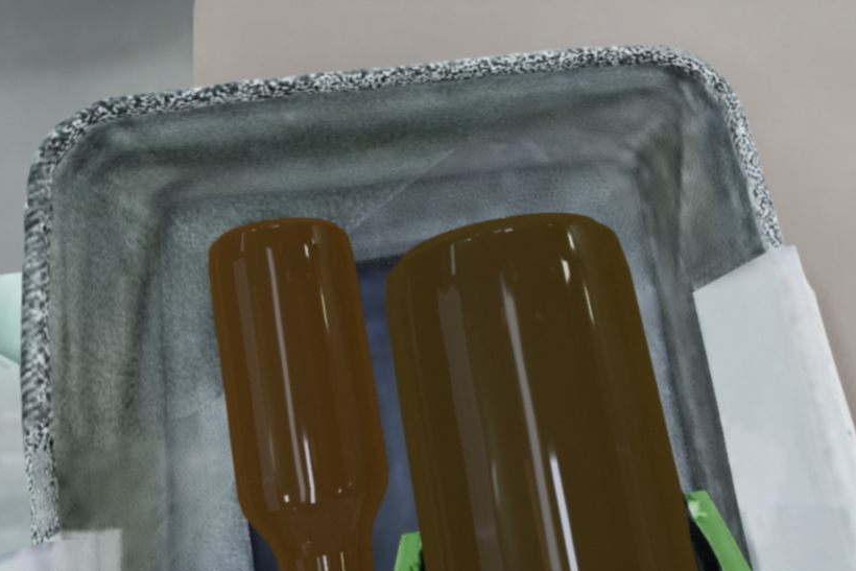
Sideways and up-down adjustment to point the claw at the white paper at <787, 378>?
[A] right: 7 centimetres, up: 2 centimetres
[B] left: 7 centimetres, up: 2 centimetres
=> A
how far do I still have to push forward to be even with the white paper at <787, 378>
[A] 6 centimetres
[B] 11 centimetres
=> A
